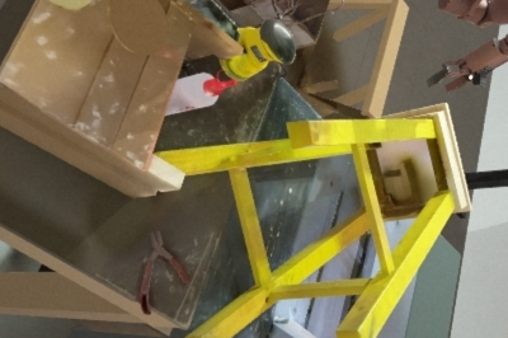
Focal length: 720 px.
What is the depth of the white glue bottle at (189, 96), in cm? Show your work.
Actual size ≈ 5.8 cm
Endpoints: (185, 77), (192, 109)
Size in pixels = √((192 − 185)² + (109 − 77)²) = 33 px
Distance = focal length × actual size / size in pixels = 720 × 5.8 / 33 = 126.5 cm
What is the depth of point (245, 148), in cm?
153.0
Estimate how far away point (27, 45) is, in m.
1.098
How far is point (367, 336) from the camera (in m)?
1.193
